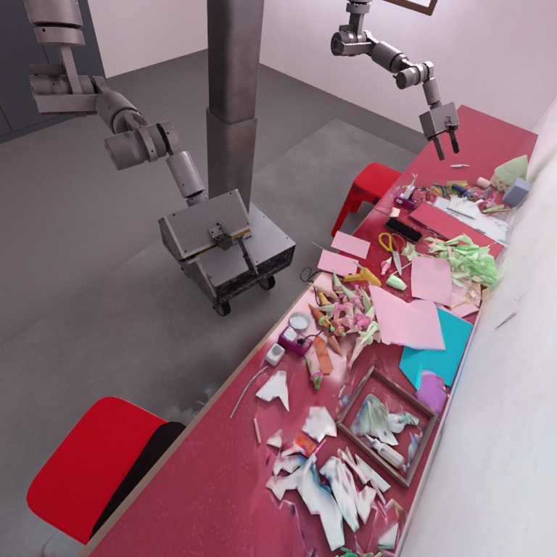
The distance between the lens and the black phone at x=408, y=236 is 58.6in.
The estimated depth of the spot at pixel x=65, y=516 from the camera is 37.0in.
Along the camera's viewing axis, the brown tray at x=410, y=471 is 34.8in out.
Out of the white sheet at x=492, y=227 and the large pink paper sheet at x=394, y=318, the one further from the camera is the white sheet.
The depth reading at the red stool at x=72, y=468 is 39.7in.
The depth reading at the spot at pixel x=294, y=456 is 34.7in.
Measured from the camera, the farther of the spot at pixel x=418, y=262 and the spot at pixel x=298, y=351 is the spot at pixel x=418, y=262.
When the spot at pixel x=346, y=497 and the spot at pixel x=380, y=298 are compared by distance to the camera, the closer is the spot at pixel x=346, y=497.
